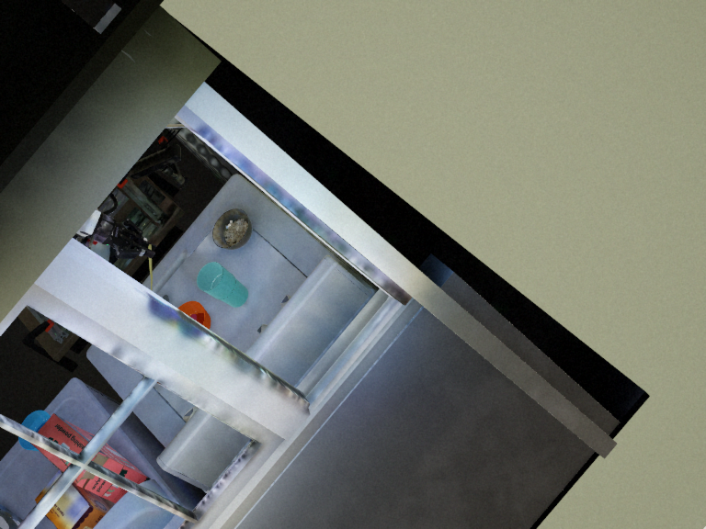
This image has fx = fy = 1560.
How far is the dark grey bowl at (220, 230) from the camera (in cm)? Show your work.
True size ≈ 11.9 cm
Opposite edges: (217, 246), (247, 215)
Size in pixels = √((247 - 217)² + (246 - 215)²) = 43 px
Distance = focal length × true size / size in pixels = 1560 × 11.9 / 43 = 431.7 cm
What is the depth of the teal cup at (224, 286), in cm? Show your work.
True size ≈ 15.4 cm
Opposite edges: (200, 270), (246, 300)
Size in pixels = √((246 - 200)² + (300 - 270)²) = 55 px
Distance = focal length × true size / size in pixels = 1560 × 15.4 / 55 = 436.8 cm
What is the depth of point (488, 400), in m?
4.122
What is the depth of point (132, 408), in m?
3.413
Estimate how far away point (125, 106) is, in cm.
296.2
